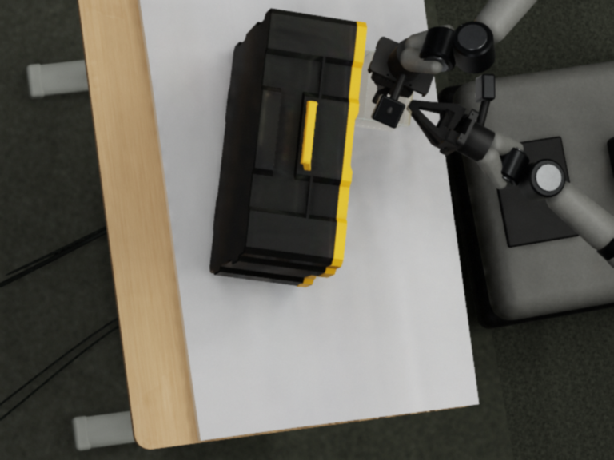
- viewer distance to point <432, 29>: 3.5m
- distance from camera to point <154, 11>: 3.8m
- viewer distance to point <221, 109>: 3.8m
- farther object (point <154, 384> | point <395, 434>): point <395, 434>
